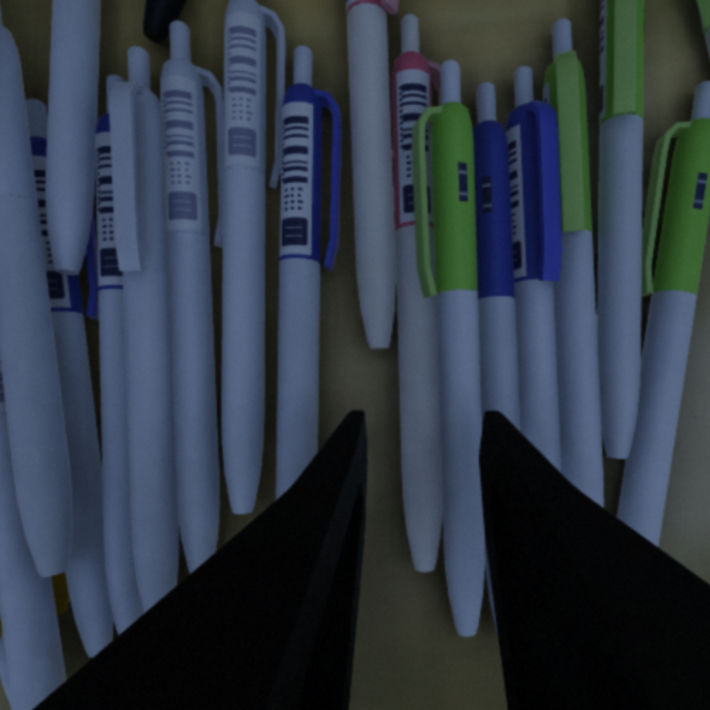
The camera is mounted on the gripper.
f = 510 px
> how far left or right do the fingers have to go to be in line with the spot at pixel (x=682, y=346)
0.066 metres to the right.
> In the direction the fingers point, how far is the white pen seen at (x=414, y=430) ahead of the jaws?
0.015 metres.
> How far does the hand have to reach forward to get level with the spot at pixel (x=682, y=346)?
0.029 metres.
